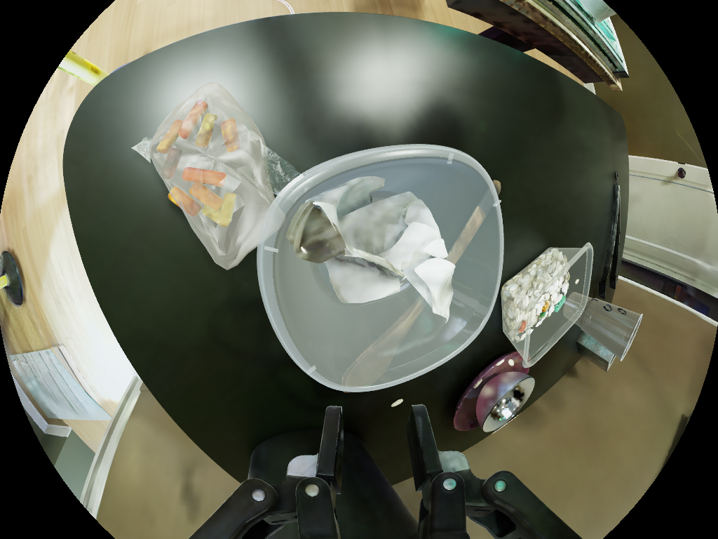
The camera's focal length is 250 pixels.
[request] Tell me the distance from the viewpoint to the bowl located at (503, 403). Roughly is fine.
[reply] Depth: 0.37 m.
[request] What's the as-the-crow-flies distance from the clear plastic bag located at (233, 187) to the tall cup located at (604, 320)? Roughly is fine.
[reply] 0.58 m
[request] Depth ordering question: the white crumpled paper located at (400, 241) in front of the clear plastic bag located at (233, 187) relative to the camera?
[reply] No.
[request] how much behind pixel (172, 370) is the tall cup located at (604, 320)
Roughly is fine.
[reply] Estimated 0.09 m.
